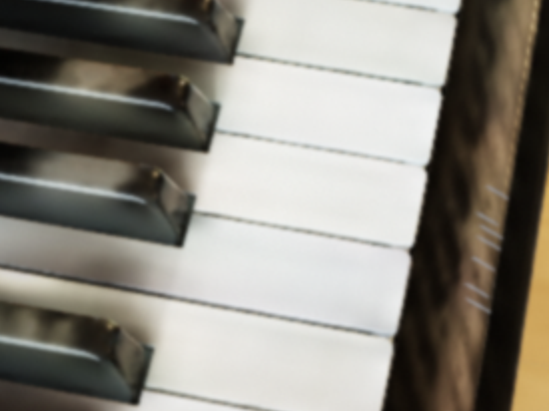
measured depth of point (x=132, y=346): 19 inches
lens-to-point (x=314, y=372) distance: 19 inches
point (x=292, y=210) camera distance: 20 inches
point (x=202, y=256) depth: 20 inches
